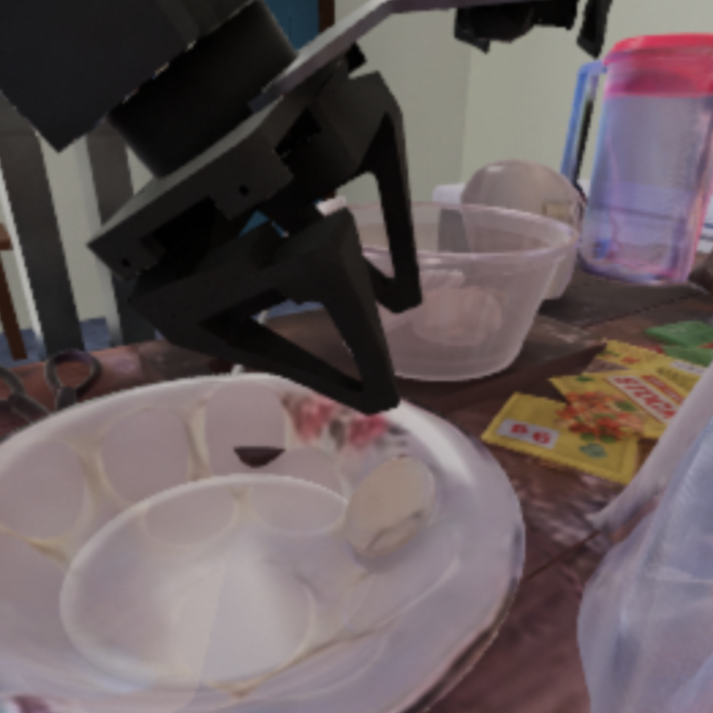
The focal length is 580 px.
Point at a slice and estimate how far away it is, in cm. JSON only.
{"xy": [390, 491], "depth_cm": 24.6}
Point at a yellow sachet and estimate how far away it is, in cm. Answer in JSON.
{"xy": [654, 360], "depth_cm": 42.6}
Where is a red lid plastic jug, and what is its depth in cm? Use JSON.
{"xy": [662, 104], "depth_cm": 55.4}
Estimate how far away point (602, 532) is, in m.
0.260
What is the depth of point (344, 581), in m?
0.223
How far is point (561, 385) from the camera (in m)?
0.379
